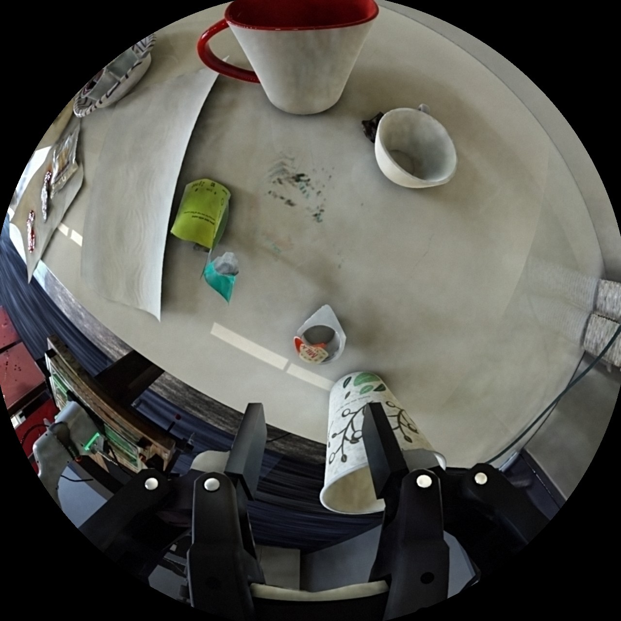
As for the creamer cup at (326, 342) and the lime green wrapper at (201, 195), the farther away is the creamer cup.
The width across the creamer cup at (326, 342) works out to 38 millimeters.
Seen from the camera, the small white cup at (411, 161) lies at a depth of 149 millimeters.
